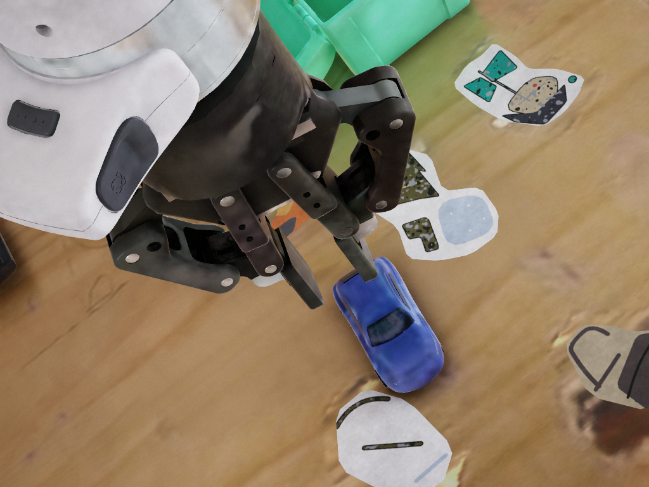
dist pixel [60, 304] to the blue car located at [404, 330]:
0.192 m
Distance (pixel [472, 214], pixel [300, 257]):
0.131 m
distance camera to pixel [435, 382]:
0.946 m
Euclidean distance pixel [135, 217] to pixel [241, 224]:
0.042 m
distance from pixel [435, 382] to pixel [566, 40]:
0.189 m
